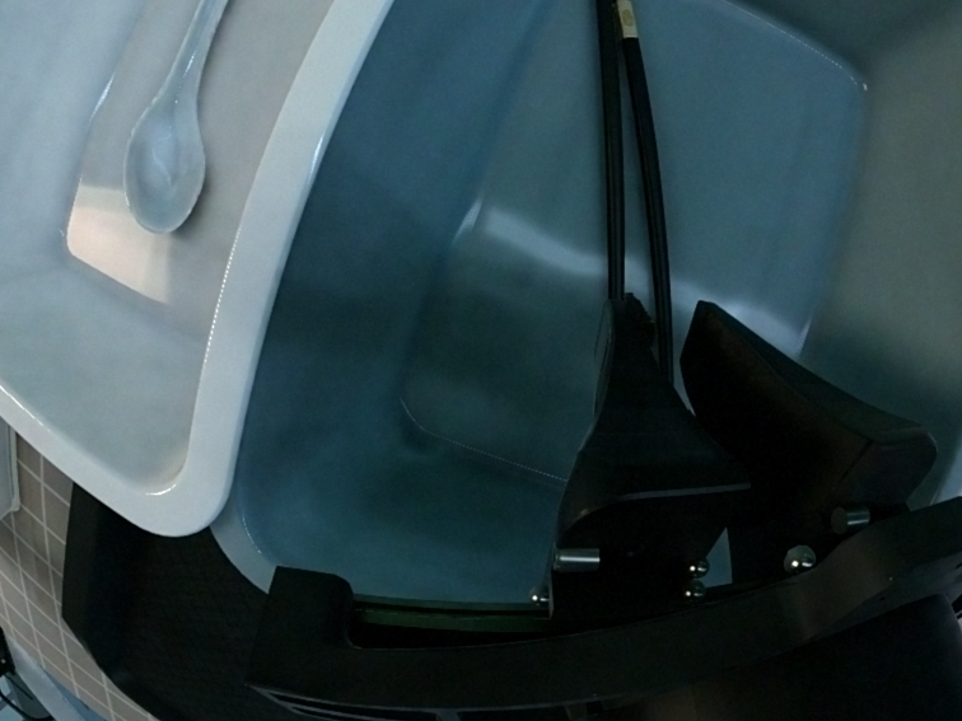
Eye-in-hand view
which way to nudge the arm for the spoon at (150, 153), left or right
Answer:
left
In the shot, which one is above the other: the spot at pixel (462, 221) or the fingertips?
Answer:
the spot at pixel (462, 221)
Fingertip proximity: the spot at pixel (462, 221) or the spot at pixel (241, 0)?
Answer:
the spot at pixel (462, 221)
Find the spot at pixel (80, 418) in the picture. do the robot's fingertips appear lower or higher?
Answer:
higher
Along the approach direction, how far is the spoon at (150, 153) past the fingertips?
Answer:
8.2 centimeters
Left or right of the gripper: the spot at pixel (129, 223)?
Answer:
left
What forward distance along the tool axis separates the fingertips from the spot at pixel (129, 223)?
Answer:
8.2 centimeters
